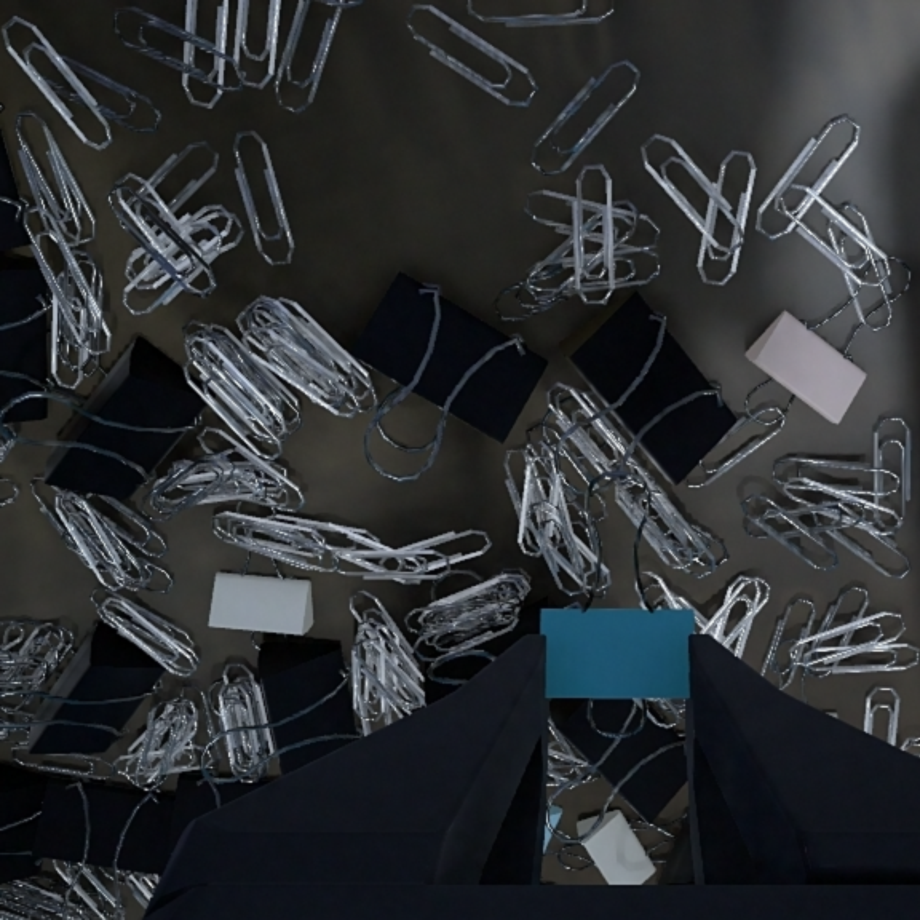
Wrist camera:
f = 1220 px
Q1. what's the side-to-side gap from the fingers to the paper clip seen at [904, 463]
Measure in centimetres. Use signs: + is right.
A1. +5.5

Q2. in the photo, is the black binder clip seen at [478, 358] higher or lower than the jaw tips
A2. higher

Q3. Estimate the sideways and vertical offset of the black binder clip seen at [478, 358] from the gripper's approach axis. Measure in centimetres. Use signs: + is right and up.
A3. [-2.5, +1.8]

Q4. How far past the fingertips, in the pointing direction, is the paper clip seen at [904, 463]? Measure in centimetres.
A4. 7.6

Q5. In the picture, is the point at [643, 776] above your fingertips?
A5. no

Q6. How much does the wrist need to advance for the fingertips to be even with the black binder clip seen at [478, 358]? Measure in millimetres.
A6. 76

